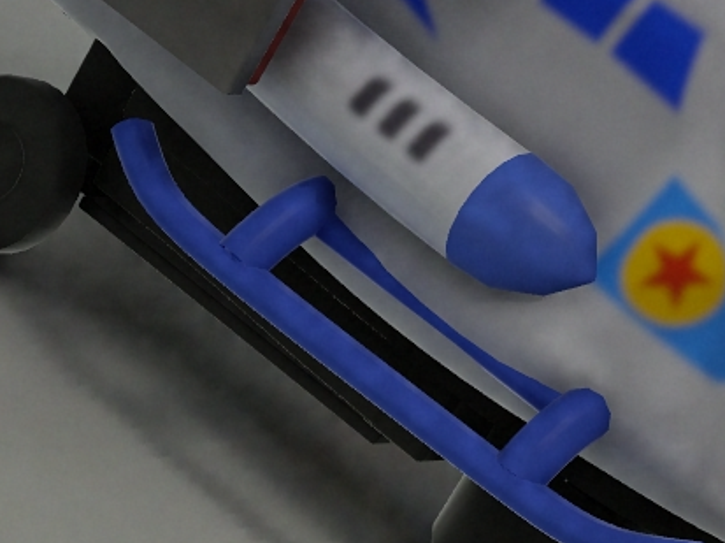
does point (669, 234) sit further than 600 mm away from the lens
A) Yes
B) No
B) No
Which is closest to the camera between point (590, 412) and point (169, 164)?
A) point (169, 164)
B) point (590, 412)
B) point (590, 412)
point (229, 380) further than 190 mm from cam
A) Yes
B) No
A) Yes
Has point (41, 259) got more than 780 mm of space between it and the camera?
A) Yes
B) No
B) No
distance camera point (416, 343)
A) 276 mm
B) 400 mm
B) 400 mm
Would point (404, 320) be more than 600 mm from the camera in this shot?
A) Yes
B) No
B) No
